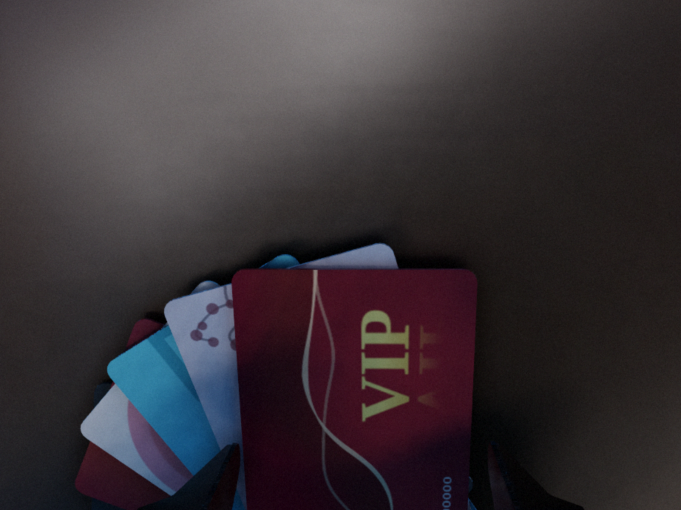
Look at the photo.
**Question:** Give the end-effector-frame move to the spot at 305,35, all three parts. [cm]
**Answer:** Left: 1.2 centimetres, up: 9.2 centimetres and forward: 1.9 centimetres.

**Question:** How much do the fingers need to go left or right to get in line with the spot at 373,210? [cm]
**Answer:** Right: 0.2 centimetres.

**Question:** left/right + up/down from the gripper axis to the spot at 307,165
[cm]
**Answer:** Left: 1.3 centimetres and up: 6.3 centimetres.

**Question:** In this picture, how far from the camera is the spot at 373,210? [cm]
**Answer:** 18.4 centimetres.

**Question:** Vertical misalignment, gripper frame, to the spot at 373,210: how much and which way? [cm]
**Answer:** Up: 5.3 centimetres.

